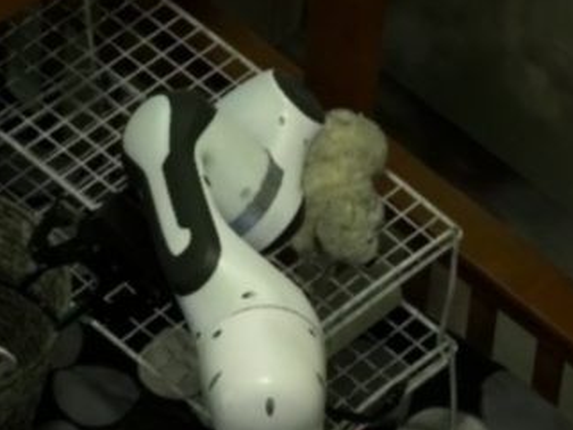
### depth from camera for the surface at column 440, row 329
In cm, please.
Maybe 446 centimeters.

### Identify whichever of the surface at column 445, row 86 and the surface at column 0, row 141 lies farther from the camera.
Looks like the surface at column 445, row 86.

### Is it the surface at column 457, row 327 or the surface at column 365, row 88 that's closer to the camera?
Going with the surface at column 365, row 88.

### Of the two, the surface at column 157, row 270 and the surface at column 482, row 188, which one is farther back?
The surface at column 482, row 188 is further away.

